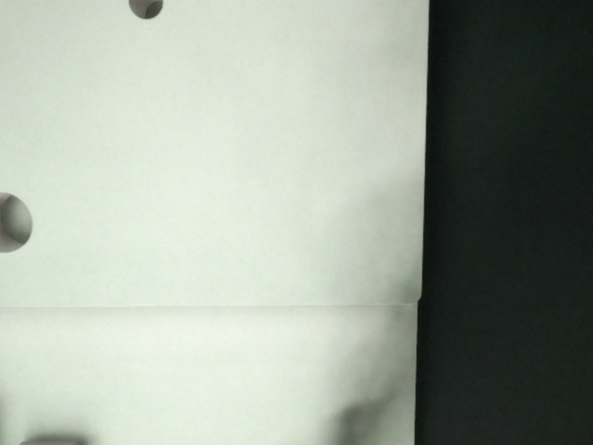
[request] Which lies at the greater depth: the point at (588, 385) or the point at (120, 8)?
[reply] point at (588, 385)
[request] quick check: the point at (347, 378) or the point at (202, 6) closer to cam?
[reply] point at (202, 6)
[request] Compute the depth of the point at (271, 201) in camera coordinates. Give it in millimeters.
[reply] 137
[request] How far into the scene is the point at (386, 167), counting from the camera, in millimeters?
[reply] 136
